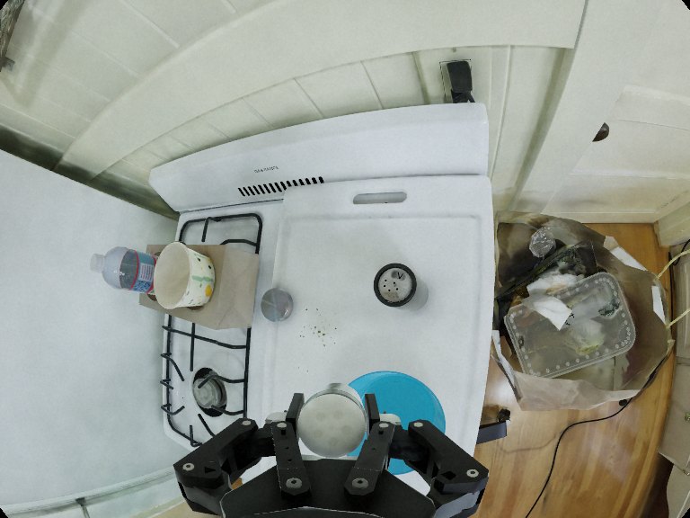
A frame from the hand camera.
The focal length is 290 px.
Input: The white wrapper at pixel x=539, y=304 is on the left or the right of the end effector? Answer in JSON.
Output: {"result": "right"}
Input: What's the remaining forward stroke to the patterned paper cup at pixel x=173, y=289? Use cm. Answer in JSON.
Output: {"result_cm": 18.5}
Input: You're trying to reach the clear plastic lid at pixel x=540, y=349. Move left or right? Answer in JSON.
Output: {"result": "right"}
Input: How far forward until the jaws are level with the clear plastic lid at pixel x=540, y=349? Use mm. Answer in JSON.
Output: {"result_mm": 221}
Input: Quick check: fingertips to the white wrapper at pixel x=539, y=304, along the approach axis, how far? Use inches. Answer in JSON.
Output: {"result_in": 9.1}
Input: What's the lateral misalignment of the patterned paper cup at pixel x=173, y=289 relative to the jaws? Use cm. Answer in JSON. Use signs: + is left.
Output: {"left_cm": 24.1}
